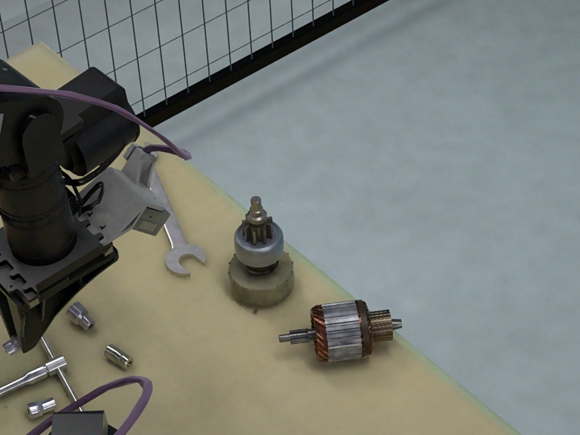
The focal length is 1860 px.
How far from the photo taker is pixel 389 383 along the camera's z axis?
65.07 inches

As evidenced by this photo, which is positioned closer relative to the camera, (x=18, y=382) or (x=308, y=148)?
(x=18, y=382)

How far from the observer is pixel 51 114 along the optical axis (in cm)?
142.9

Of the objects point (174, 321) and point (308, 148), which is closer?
point (174, 321)

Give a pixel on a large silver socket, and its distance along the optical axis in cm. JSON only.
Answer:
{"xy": [83, 319], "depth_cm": 170.2}

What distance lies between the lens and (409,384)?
65.01 inches

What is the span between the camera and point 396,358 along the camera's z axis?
167.2 cm

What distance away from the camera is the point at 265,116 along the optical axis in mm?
3023

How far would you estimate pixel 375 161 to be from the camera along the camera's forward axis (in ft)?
9.65

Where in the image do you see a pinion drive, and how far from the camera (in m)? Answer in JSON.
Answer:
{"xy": [250, 276], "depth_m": 1.712}

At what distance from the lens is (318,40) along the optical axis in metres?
3.15

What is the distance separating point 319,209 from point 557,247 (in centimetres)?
36.9

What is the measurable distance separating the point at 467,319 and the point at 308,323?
1027 millimetres

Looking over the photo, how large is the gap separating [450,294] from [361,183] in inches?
10.52

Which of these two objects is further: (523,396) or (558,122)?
(558,122)

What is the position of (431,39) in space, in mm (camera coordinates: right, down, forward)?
(238, -301, 3142)

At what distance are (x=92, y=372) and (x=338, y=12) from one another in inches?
58.89

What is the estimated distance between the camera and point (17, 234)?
152.1cm

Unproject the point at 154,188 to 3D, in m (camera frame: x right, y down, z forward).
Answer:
(-0.133, -0.028, 1.829)
